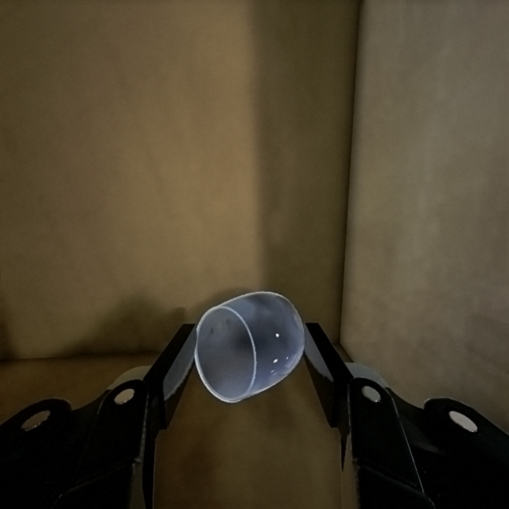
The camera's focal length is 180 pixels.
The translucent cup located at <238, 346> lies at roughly 8 centimetres from the camera.
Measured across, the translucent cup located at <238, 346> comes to 6 centimetres.
